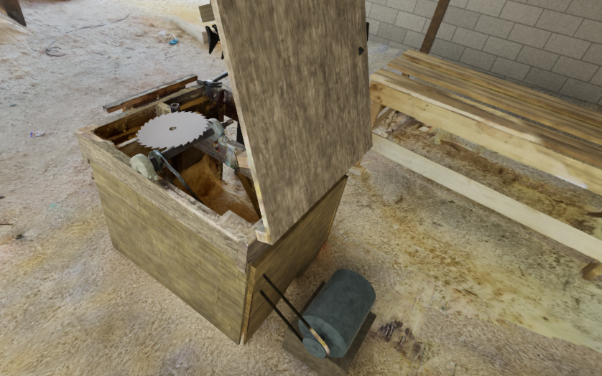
the grey circular saw blade at (x=184, y=129) observed depth = 1.43m
the pale wooden stand at (x=478, y=125) distance from viewpoint = 2.01m
lens-to-hinged table lid at (x=284, y=95) distance = 1.02m
deeper of pixel (x=321, y=118) and pixel (x=322, y=371) = pixel (x=322, y=371)
dist the pale wooden stand at (x=478, y=125) to pixel (x=322, y=371) = 1.52m
distance from the hinged table lid at (x=284, y=95) to pixel (x=213, y=0) = 0.33m
pixel (x=213, y=0) z distance from camera = 0.76m
sensor-to-pixel (x=323, y=5) distance = 1.11m
